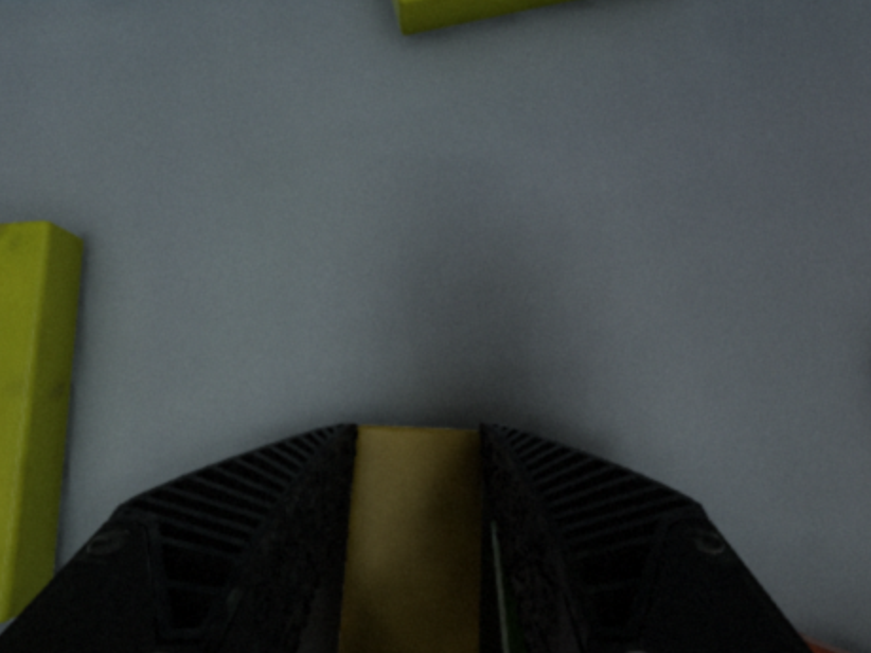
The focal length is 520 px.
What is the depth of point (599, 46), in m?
0.163
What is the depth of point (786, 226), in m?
0.149
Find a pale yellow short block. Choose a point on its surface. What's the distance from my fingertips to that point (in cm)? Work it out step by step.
Where the fingertips would meet: pixel (419, 444), depth ≈ 12.6 cm
Pale yellow short block: pixel (432, 477), depth ≈ 11.7 cm
Forward = object depth - fingertip depth = 11.7 - 12.6 = -0.9 cm
Right of the fingertips ≈ 0.3 cm
Down from the fingertips ≈ 0.5 cm
Straight-line distance = √(forward² + right² + down²) = √((-0.9)² + 0.3² + 0.5²) = 1.1 cm
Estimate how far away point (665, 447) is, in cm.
13.3
